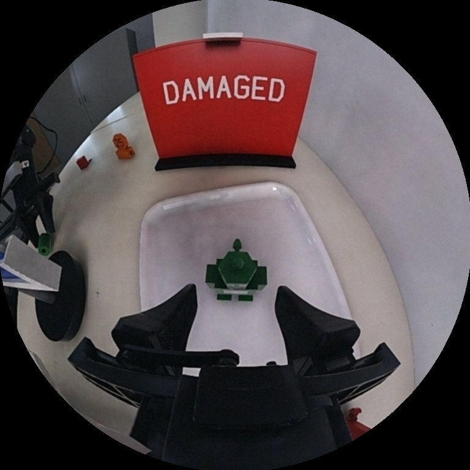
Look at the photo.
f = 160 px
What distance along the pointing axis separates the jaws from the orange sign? 170 millimetres
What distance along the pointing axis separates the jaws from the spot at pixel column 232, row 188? 102 millimetres
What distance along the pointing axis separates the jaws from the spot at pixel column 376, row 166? 68 millimetres
